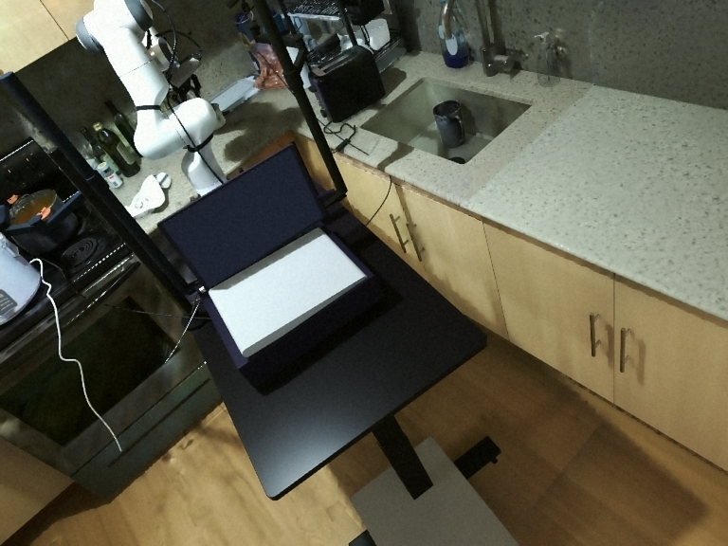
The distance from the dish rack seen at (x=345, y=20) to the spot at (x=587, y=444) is one hundred seventy-five centimetres.
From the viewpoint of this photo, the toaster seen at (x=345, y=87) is two hundred two centimetres away.
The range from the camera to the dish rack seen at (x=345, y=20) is two hundred three centimetres.
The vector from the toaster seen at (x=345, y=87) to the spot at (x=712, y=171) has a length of one hundred twenty-three centimetres.
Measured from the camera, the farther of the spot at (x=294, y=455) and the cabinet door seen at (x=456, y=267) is the cabinet door seen at (x=456, y=267).
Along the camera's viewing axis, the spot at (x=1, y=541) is two hundred twenty centimetres out.
